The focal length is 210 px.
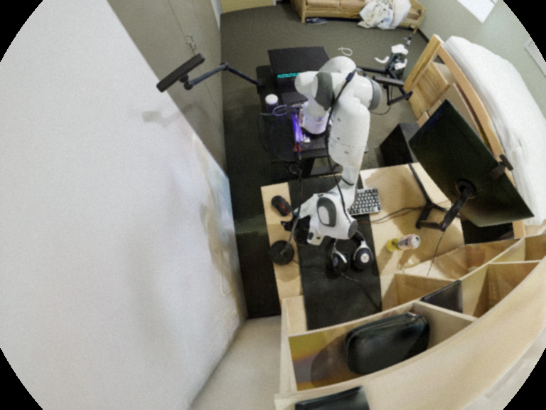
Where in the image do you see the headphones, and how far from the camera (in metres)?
(360, 257), 0.931 metres

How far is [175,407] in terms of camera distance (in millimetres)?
377

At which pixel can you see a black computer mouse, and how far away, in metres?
[286, 210], 1.033 metres

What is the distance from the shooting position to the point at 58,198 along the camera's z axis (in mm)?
248

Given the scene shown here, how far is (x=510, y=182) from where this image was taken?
0.479m

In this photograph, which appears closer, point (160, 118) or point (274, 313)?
point (160, 118)

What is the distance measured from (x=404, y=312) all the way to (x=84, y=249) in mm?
809

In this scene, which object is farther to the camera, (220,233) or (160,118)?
(220,233)

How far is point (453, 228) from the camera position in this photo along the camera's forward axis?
97.7cm

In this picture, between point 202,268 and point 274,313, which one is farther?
point 274,313

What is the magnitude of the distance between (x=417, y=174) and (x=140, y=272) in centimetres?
141.7

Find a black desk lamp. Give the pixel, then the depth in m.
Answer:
(282, 256), 0.988 m

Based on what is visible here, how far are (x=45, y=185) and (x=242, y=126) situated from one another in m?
1.979

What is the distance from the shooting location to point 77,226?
291 millimetres

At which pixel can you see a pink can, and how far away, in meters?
(415, 238), 0.762 meters

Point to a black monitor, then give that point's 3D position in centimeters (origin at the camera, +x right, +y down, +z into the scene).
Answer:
(461, 149), at (79.7, -23.6, 62.3)

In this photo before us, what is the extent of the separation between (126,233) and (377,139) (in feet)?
7.246

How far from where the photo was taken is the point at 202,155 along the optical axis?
1.232 meters

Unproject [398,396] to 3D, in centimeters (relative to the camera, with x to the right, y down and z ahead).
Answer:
(21.0, 32.1, 20.5)

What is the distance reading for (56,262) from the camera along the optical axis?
22.1cm

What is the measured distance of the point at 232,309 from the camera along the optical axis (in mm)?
1263

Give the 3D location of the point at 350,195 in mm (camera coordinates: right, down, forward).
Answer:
(279, -35, 734)
